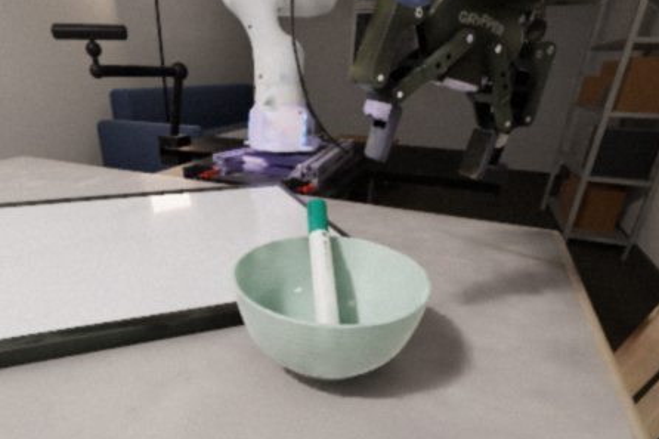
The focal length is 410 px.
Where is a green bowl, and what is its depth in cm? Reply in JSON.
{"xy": [278, 277], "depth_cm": 37.2}
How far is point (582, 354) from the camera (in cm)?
34.5
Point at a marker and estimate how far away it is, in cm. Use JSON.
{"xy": [324, 297], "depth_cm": 32.5}
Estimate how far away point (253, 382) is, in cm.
30.8
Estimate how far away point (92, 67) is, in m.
1.040
